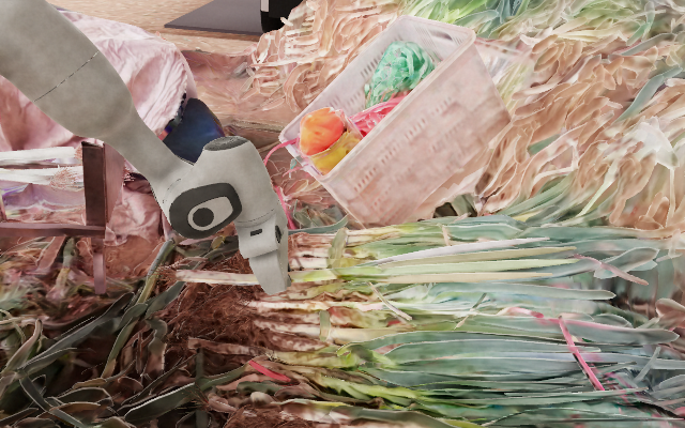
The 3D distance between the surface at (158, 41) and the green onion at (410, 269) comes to 45 in.
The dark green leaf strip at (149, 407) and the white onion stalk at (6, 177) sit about 26 in from each other.
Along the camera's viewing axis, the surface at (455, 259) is 37 in out.
